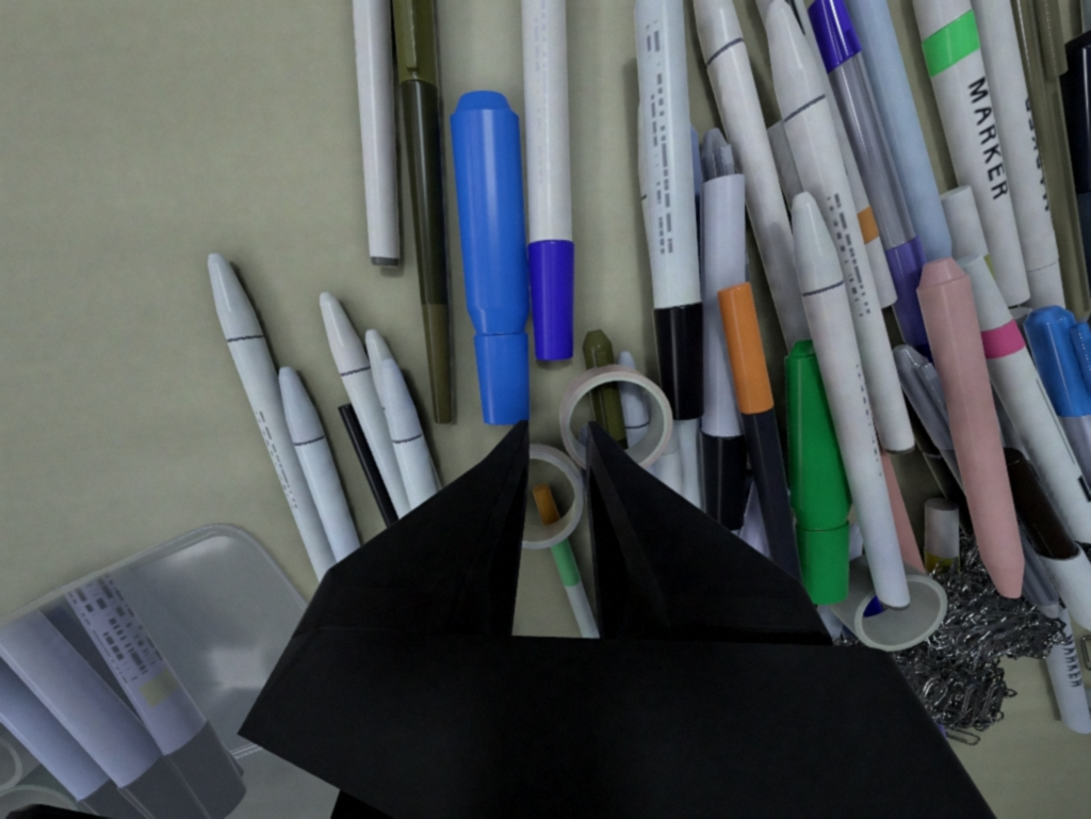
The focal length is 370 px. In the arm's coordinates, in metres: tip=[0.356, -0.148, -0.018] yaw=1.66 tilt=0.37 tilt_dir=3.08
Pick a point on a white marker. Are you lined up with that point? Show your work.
White marker: at (662, 51)
Where the gripper would land: (551, 399)
Gap right in the image ≈ 0.030 m
Gap up in the image ≈ 0.116 m
Image right, in the arm's axes = (cos(yaw), sin(yaw)) = (cos(1.66), sin(1.66)) = (-0.089, 0.996)
Image up, in the arm's axes = (-sin(yaw), cos(yaw)) = (-0.996, -0.089)
Move = gap right · image right + gap up · image up = 0.030 · (-0.089, 0.996) + 0.116 · (-0.996, -0.089) = (-0.118, 0.020) m
Goal = tip + move = (0.356, -0.148) + (-0.118, 0.020) = (0.238, -0.128) m
Distance to move = √((-0.118)² + 0.020²) = 0.120 m
Lined up (within 0.02 m)? 0.120 ≥ 0.02, so no
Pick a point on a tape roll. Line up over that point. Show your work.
Tape roll: at (660, 407)
Where the gripper would land: (551, 399)
Gap right in the image ≈ 0.040 m
Gap up in the image ≈ 0.003 m
Image right, in the arm's axes = (cos(yaw), sin(yaw)) = (cos(1.66), sin(1.66)) = (-0.089, 0.996)
Image up, in the arm's axes = (-sin(yaw), cos(yaw)) = (-0.996, -0.089)
Move = gap right · image right + gap up · image up = 0.040 · (-0.089, 0.996) + 0.003 · (-0.996, -0.089) = (-0.007, 0.040) m
Goal = tip + move = (0.356, -0.148) + (-0.007, 0.040) = (0.349, -0.108) m
Distance to move = √((-0.007)² + 0.040²) = 0.041 m
Lined up already (within 0.02 m)? 0.041 ≥ 0.02, so no
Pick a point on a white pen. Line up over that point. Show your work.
White pen: at (833, 350)
Where the gripper would land: (551, 399)
Gap right in the image ≈ 0.099 m
Gap up in the image ≈ 0.027 m
Image right, in the arm's axes = (cos(yaw), sin(yaw)) = (cos(1.66), sin(1.66)) = (-0.089, 0.996)
Image up, in the arm's axes = (-sin(yaw), cos(yaw)) = (-0.996, -0.089)
Move = gap right · image right + gap up · image up = 0.099 · (-0.089, 0.996) + 0.027 · (-0.996, -0.089) = (-0.036, 0.096) m
Goal = tip + move = (0.356, -0.148) + (-0.036, 0.096) = (0.320, -0.052) m
Distance to move = √((-0.036)² + 0.096²) = 0.103 m
Lined up already (within 0.02 m)? 0.103 ≥ 0.02, so no
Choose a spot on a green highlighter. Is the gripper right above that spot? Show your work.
Green highlighter: at (815, 483)
Where the gripper would land: (551, 399)
Gap right in the image ≈ 0.109 m
Gap up in the image ≈ -0.029 m
Image right, in the arm's axes = (cos(yaw), sin(yaw)) = (cos(1.66), sin(1.66)) = (-0.089, 0.996)
Image up, in the arm's axes = (-sin(yaw), cos(yaw)) = (-0.996, -0.089)
Move = gap right · image right + gap up · image up = 0.109 · (-0.089, 0.996) + (-0.029) · (-0.996, -0.089) = (0.019, 0.111) m
Goal = tip + move = (0.356, -0.148) + (0.019, 0.111) = (0.375, -0.037) m
Distance to move = √(0.019² + 0.111²) = 0.113 m
Lined up (within 0.02 m)? 0.113 ≥ 0.02, so no
